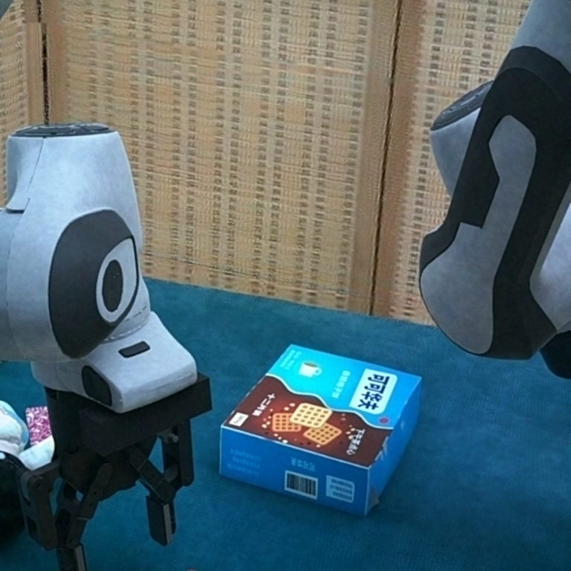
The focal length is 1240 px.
The width of the cookie box at (361, 435) is about 158mm.
The cookie box at (361, 435) appears at a camera distance of 1108mm.
